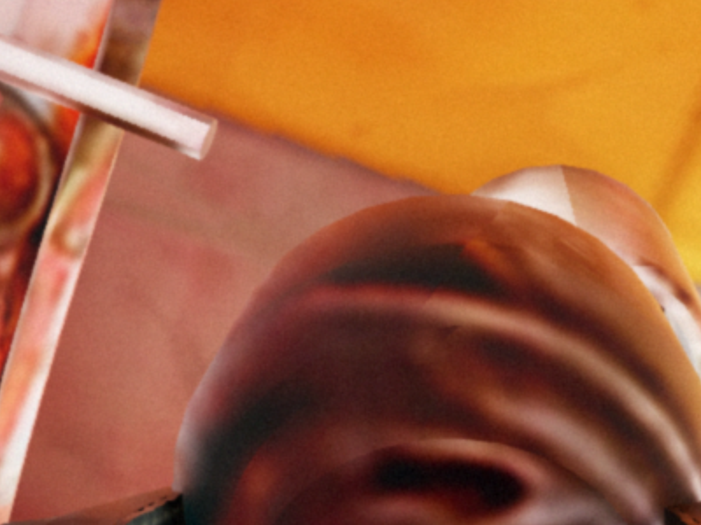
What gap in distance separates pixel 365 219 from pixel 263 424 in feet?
0.099

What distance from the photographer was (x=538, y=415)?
0.103 meters

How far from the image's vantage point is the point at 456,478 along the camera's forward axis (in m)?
0.101

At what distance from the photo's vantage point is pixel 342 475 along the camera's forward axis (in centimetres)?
10.3

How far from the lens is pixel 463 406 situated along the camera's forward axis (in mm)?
103

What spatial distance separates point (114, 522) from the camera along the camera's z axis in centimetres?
10.4

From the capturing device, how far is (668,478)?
0.110 m

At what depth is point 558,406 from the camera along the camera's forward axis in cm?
10.5

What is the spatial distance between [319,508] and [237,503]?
0.013 m

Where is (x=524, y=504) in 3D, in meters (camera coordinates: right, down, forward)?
(0.017, 0.023, 0.102)

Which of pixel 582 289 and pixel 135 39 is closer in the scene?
pixel 582 289

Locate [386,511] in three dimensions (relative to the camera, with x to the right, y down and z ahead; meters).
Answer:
(0.003, 0.024, 0.103)

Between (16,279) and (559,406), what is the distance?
15.1cm

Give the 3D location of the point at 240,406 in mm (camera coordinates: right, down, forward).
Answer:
(-11, 15, 114)

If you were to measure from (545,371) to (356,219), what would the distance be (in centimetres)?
3.5

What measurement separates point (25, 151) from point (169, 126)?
6.1 centimetres

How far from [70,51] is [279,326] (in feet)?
0.375

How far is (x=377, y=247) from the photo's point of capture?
118 millimetres

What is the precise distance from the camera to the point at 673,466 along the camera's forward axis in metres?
0.110
